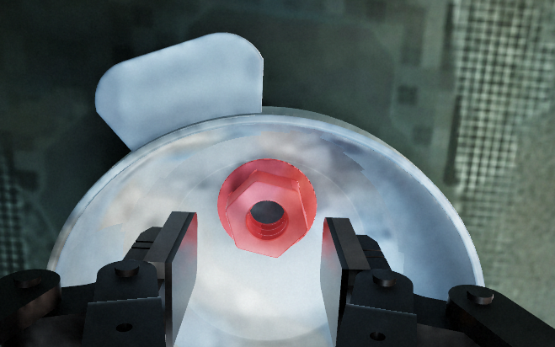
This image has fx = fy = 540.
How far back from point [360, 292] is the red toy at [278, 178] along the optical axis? 65 mm.
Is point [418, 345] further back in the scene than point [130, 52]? No.
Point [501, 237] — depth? 191 mm.
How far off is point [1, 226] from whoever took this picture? 188 mm.
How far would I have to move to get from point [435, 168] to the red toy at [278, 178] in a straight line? 54 mm.
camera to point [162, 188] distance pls 174 mm.
